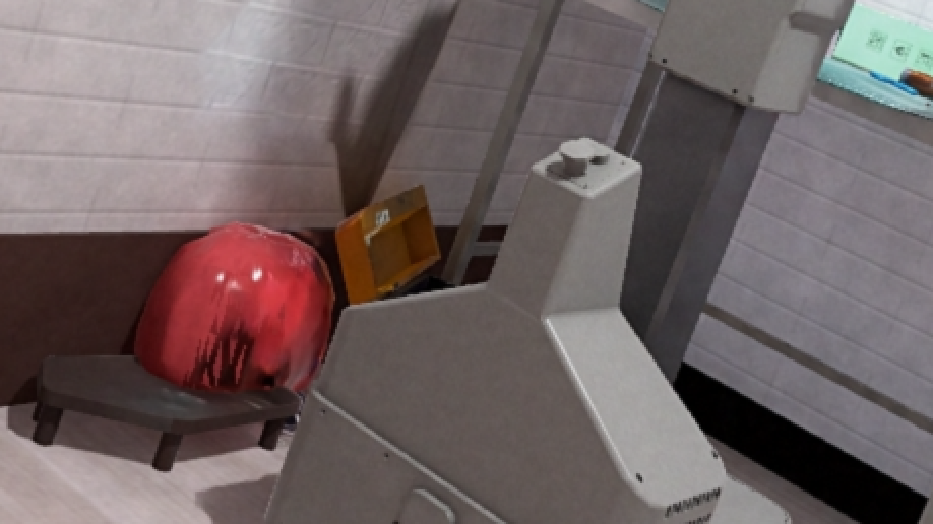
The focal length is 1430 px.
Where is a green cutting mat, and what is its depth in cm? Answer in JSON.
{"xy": [866, 90], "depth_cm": 207.1}
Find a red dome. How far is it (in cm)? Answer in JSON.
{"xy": [244, 281], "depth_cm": 204.9}
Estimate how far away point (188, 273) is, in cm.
203.3
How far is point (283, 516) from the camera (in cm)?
176.1
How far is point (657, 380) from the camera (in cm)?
168.7
